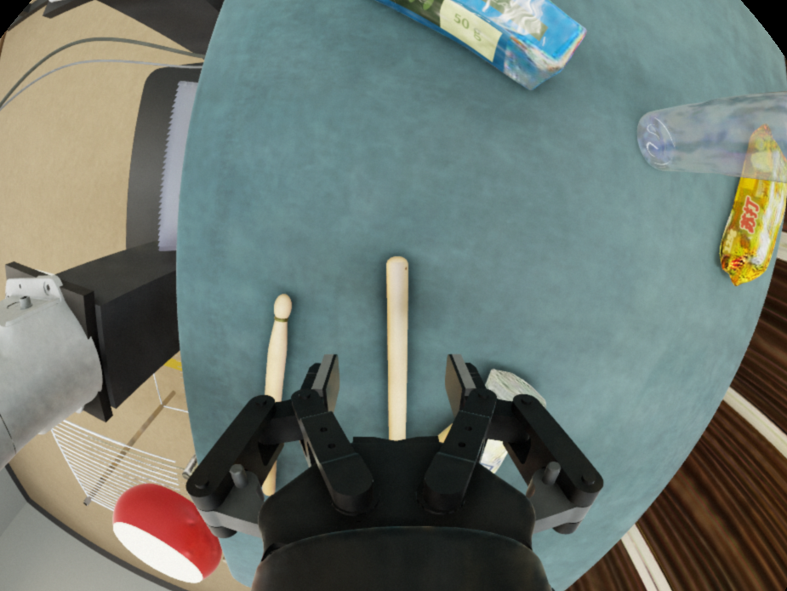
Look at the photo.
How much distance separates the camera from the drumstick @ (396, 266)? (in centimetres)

From the viewpoint of this photo, the drumstick @ (396, 266) is 22.7cm away.

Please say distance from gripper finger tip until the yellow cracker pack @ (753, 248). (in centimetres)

From the end effector fingertips to the yellow cracker pack @ (753, 248) it is 37.7cm.

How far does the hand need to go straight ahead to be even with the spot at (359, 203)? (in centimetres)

In the pointing direction, the distance still to close between the jaws and the spot at (359, 203) is 8.5cm.

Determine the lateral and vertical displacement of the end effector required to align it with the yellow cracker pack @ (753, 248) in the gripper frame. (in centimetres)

The in-plane displacement from the gripper axis to the yellow cracker pack @ (753, 248) amounts to 36.3cm right and 9.5cm up.

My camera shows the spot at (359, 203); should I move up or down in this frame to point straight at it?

To line up on the spot at (359, 203), the camera view shows the gripper should go up.

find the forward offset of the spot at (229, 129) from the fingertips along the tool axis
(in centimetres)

The spot at (229, 129) lies ahead of the gripper tips, along the gripper axis, by 8.6cm.

